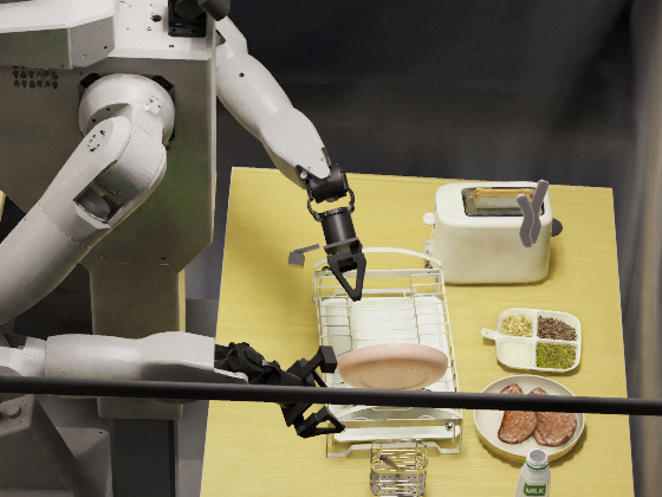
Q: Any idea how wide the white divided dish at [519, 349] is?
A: 0.19 m
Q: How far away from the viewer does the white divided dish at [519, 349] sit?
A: 4.66 m
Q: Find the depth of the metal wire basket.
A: 4.38 m
